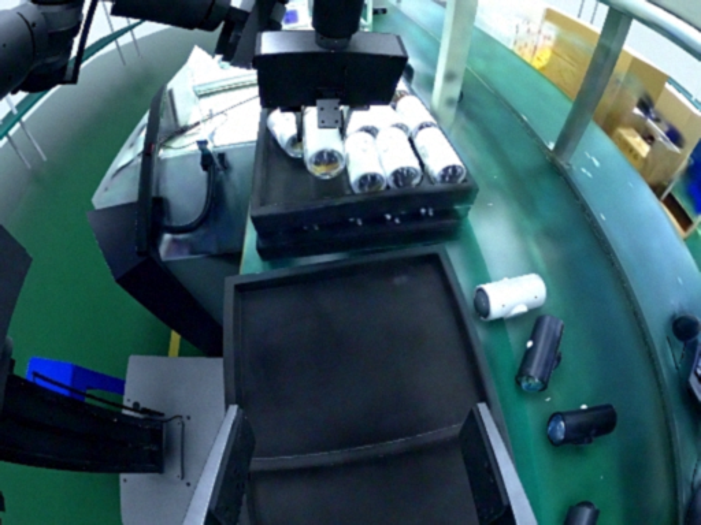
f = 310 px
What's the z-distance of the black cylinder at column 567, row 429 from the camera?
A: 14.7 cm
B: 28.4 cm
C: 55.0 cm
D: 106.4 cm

B

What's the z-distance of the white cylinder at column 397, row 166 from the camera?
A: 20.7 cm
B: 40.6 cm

B

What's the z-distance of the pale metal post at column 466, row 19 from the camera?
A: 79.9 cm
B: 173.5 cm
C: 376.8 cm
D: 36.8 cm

D

